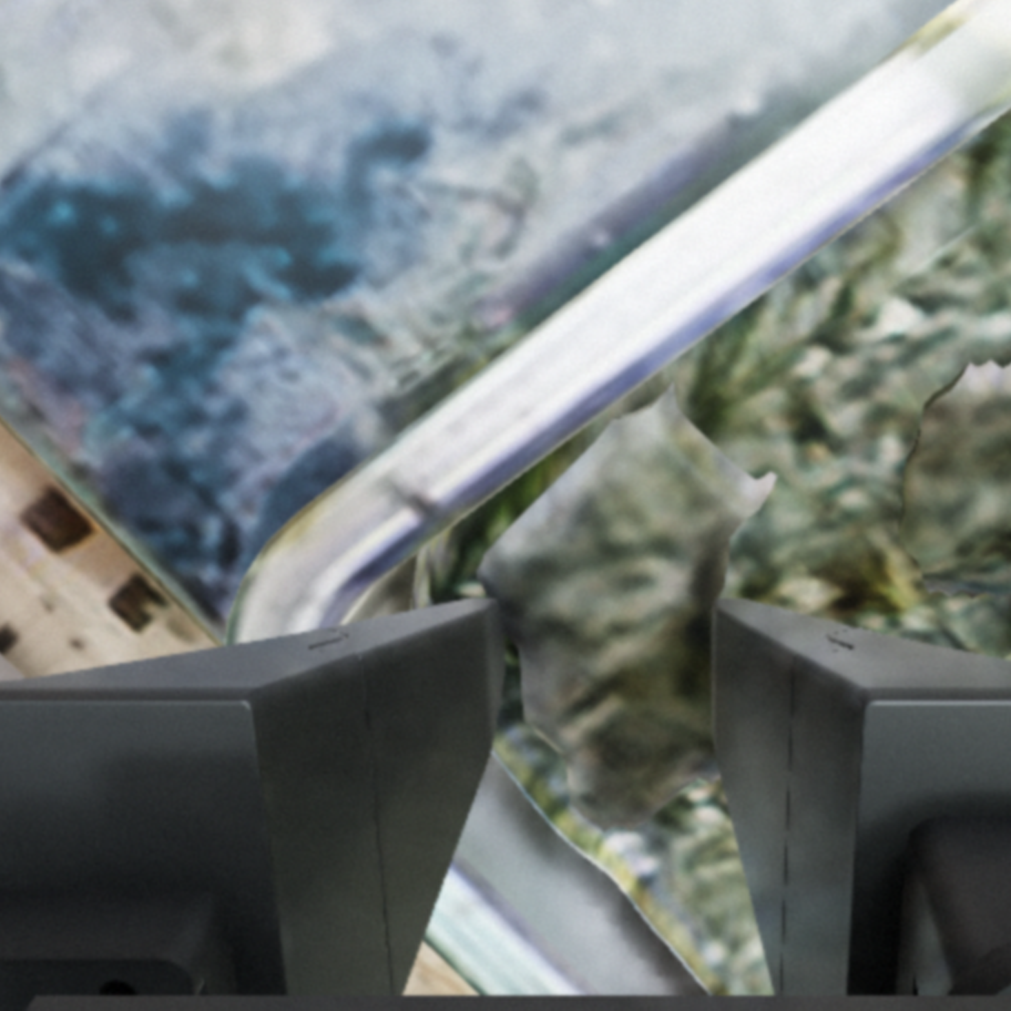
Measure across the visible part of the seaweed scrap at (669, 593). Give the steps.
Actual size: about 4.4 cm
Opposite edges: (537, 733), (773, 483)
Size in pixels = sqrt((773 - 537)^2 + (733 - 483)^2) = 344 px
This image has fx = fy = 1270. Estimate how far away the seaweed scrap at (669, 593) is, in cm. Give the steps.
Depth = focal length * actual size / size in pixels = 1270 * 4.4 / 344 = 16.2 cm
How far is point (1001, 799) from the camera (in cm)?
8.7
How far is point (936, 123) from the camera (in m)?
0.16
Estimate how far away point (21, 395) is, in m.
0.21
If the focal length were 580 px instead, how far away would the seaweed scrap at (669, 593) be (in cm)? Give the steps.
Depth = focal length * actual size / size in pixels = 580 * 4.4 / 344 = 7.4 cm
